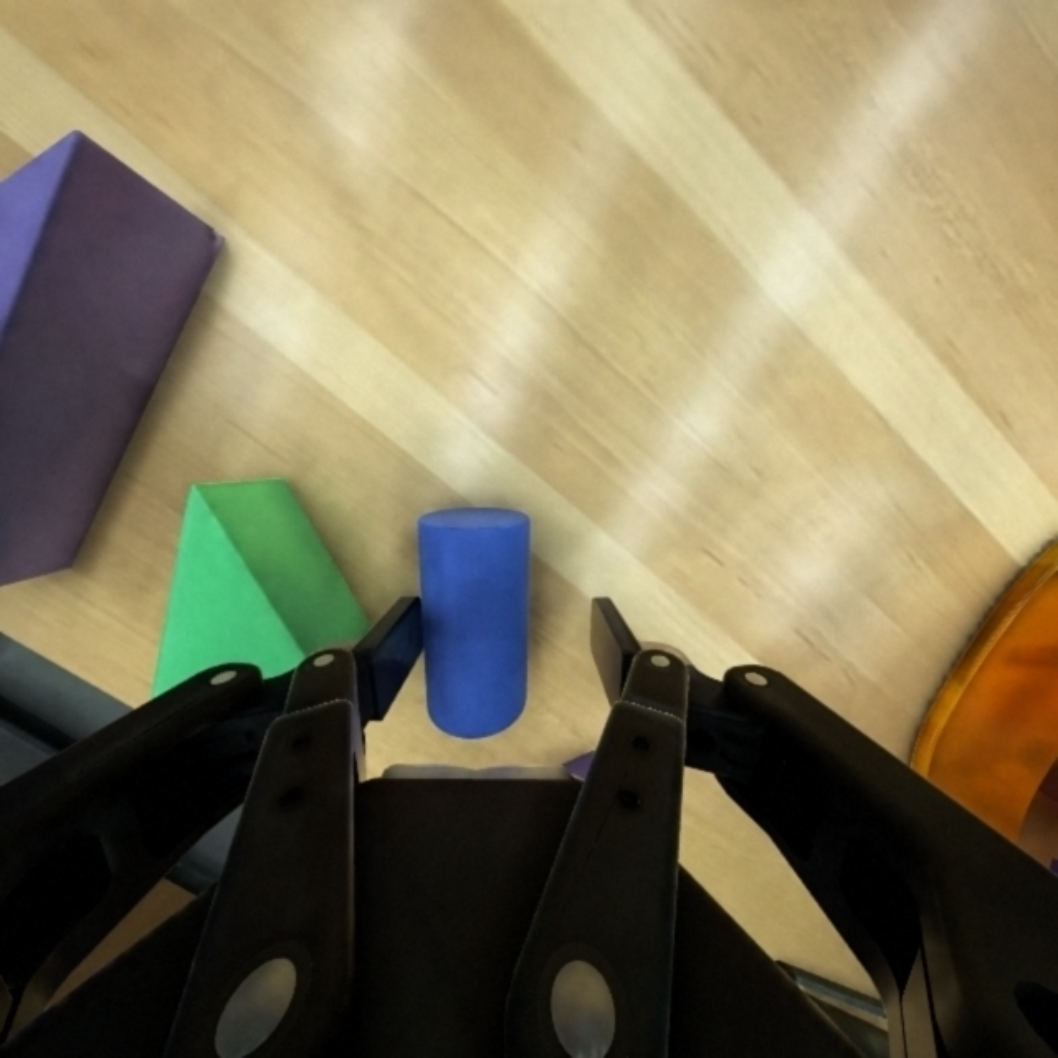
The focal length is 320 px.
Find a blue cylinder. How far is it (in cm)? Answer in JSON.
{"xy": [463, 586], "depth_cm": 9.9}
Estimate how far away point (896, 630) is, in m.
0.15
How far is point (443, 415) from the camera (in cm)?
12.7
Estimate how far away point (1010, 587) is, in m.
0.14
